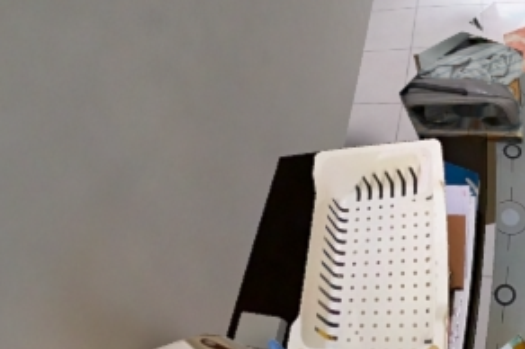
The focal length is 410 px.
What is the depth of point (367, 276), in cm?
57.3
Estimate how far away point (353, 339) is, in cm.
53.6
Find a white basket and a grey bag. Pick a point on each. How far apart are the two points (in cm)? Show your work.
White basket: pixel (369, 304), depth: about 55.1 cm
Grey bag: pixel (480, 96), depth: about 78.7 cm
Gap in the image plane: about 48.3 cm
Depth gap = 78.7 - 55.1 = 23.6 cm
Straight-line distance = sqrt(gap in the image plane^2 + depth gap^2) = sqrt(48.3^2 + 23.6^2) = 53.8 cm
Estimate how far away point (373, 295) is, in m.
0.555
